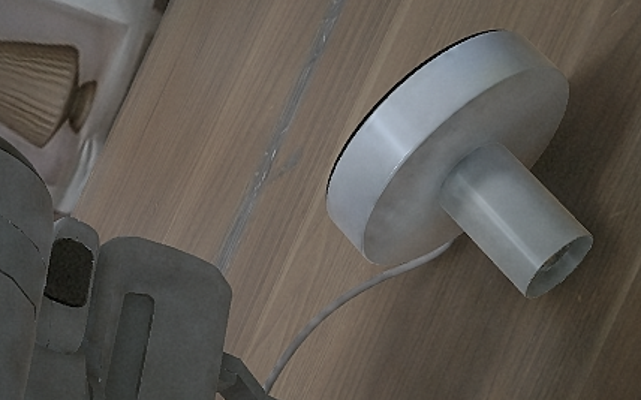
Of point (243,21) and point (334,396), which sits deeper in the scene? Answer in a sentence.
It would be point (243,21).
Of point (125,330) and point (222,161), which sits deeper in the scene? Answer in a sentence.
It would be point (222,161).
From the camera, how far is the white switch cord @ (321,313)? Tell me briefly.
About 81.1 centimetres from the camera.
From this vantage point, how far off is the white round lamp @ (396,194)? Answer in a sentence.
I'd estimate 70.8 centimetres.
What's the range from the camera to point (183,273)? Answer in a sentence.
Its depth is about 73.1 centimetres.
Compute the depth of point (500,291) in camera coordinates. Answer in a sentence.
Its depth is about 77.2 centimetres.
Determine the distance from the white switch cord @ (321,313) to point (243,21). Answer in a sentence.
My estimate is 37.1 centimetres.
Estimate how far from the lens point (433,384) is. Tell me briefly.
Somewhere near 78.7 centimetres.
